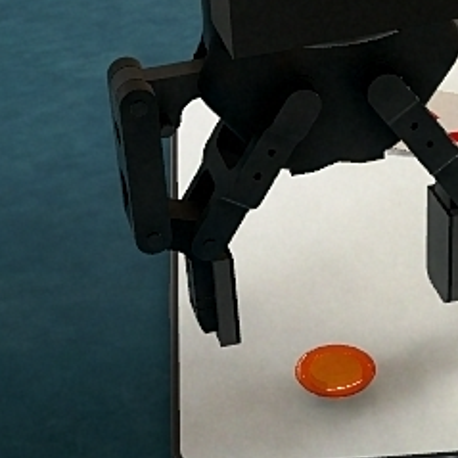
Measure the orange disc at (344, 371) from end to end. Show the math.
True size ≈ 2.8 cm
Opposite edges: (295, 371), (375, 371)
Size in the image = 375 - 295 = 80 px
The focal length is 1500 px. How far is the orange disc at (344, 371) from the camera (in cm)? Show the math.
Distance from the camera = focal length · true size / size in the image = 1500 · 2.8 / 80 = 52.5 cm
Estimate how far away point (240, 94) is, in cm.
46.1
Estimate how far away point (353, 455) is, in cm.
50.8
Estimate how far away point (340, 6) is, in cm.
37.7
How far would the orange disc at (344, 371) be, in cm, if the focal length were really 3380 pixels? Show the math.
Distance from the camera = focal length · true size / size in the image = 3380 · 2.8 / 80 = 118.3 cm
